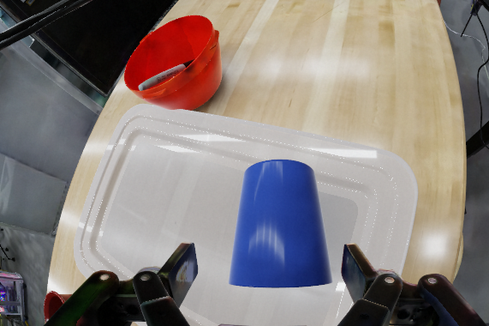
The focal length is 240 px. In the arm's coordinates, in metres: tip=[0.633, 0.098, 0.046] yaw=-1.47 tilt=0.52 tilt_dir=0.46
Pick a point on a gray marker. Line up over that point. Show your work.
Gray marker: at (153, 82)
Where the gripper would land: (271, 249)
Gap right in the picture ≈ -0.144 m
Gap up in the picture ≈ 0.171 m
Picture right, in the arm's axes = (cos(yaw), sin(yaw)) = (cos(-1.47), sin(-1.47)) = (0.101, -0.995)
Picture up, in the arm's axes = (-sin(yaw), cos(yaw)) = (0.995, 0.101)
Move = gap right × picture right + gap up × picture up = -0.144 × (0.101, -0.995) + 0.171 × (0.995, 0.101) = (0.156, 0.161) m
Goal = tip + move = (0.633, 0.098) + (0.156, 0.161) = (0.789, 0.259) m
Length of the move = √(0.156² + 0.161²) = 0.224 m
Lined up already (within 0.02 m)? 0.224 ≥ 0.02, so no
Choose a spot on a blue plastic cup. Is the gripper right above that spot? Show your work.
Blue plastic cup: at (282, 199)
Where the gripper would land: (271, 249)
Gap right in the picture ≈ 0.006 m
Gap up in the picture ≈ 0.035 m
Picture right, in the arm's axes = (cos(yaw), sin(yaw)) = (cos(-1.47), sin(-1.47)) = (0.101, -0.995)
Picture up, in the arm's axes = (-sin(yaw), cos(yaw)) = (0.995, 0.101)
Move = gap right × picture right + gap up × picture up = 0.006 × (0.101, -0.995) + 0.035 × (0.995, 0.101) = (0.035, -0.002) m
Goal = tip + move = (0.633, 0.098) + (0.035, -0.002) = (0.668, 0.096) m
Length of the move = √(0.035² + (-0.002)²) = 0.035 m
Lined up (within 0.02 m)? 0.035 ≥ 0.02, so no
